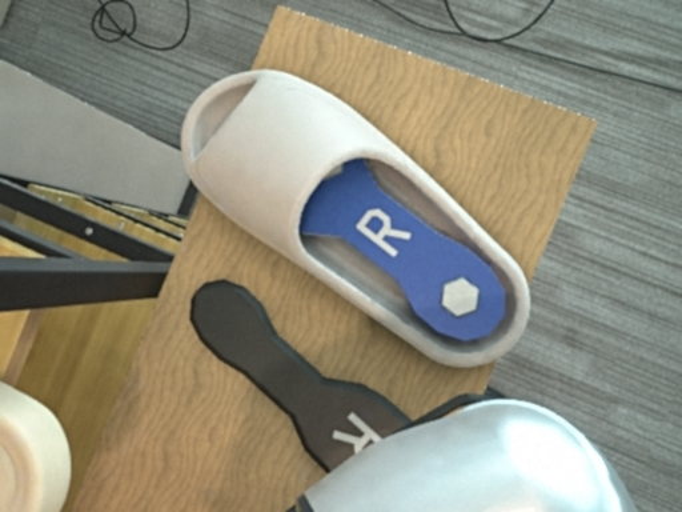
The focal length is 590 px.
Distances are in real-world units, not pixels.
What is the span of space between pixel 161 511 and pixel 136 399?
0.271 ft

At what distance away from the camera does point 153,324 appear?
43.3cm

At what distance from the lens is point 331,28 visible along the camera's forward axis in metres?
0.42

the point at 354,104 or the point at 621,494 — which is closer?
the point at 621,494

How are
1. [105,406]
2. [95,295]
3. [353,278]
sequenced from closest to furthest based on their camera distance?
[95,295]
[353,278]
[105,406]

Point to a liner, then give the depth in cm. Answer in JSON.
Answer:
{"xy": [228, 319], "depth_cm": 42.1}

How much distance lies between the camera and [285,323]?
42.0 centimetres

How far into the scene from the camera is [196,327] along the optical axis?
0.42 meters

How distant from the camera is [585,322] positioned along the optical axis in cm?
112.8

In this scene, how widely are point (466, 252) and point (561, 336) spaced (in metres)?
0.85

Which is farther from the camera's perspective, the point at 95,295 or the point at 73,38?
the point at 73,38

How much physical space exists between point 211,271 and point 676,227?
1.00 m

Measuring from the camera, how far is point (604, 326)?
3.684ft

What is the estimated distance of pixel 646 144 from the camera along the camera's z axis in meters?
1.12

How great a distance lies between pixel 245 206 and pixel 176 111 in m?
0.97

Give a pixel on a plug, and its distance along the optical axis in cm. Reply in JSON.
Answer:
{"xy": [465, 300], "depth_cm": 36.6}

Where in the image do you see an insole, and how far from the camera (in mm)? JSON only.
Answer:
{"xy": [404, 236], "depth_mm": 373}

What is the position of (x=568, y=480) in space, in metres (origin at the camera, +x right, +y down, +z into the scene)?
(0.078, 0.077, 0.203)

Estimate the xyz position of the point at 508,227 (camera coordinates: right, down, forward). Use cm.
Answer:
(11.4, -2.0, 40.1)

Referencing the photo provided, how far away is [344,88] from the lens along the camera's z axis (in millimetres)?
419
